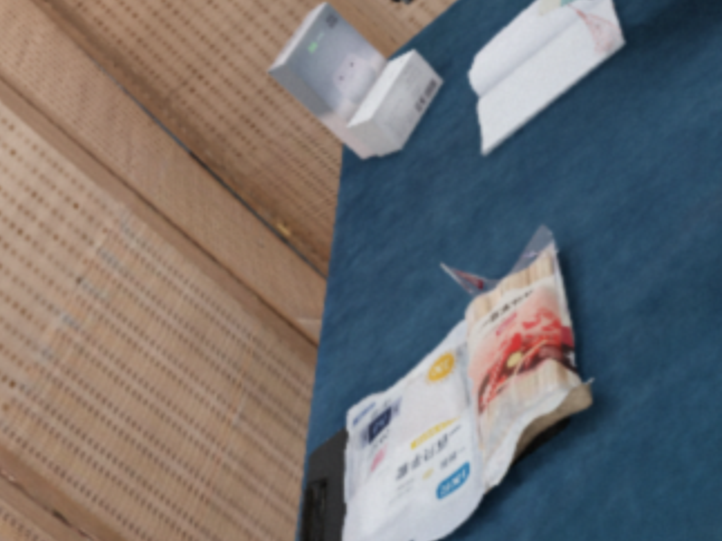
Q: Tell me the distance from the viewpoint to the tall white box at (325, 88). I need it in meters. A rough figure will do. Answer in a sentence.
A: I'd estimate 1.8 m.
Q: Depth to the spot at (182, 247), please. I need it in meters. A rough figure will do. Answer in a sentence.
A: The spot at (182, 247) sits about 2.2 m away.
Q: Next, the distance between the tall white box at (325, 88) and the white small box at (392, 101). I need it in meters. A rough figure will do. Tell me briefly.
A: Close to 0.1 m.
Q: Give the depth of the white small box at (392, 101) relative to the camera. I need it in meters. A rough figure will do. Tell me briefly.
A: 1.8 m from the camera.
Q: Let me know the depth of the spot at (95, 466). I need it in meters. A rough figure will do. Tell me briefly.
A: Looks like 1.9 m.
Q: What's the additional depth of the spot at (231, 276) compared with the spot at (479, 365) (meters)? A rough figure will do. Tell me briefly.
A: Roughly 1.0 m.
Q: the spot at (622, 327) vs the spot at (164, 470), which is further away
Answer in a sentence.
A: I'd go with the spot at (164, 470).
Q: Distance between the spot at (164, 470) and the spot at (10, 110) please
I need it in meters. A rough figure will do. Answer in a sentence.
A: They're about 0.6 m apart.
